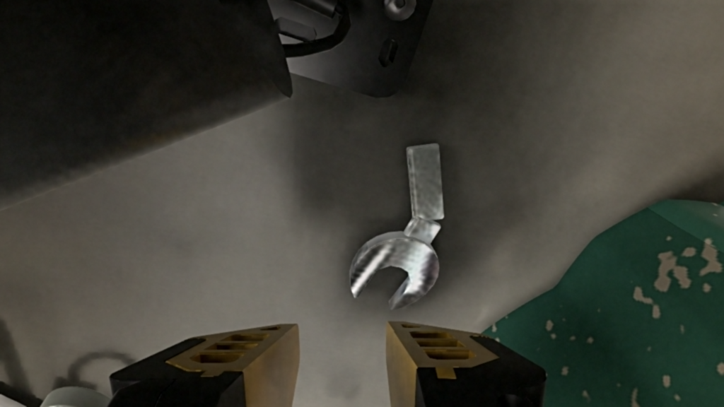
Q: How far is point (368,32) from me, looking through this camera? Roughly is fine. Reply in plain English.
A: It's about 17 centimetres away.
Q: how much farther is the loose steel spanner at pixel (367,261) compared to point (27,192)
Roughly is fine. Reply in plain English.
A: Roughly 16 centimetres.
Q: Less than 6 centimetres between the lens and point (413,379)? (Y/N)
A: N.
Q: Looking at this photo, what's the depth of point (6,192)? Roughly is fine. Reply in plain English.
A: It's about 6 centimetres away.
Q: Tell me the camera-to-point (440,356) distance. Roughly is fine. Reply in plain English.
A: About 11 centimetres.
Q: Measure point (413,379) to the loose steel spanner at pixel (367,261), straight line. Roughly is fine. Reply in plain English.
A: It's about 13 centimetres.
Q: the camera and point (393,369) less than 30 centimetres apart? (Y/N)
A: Y.
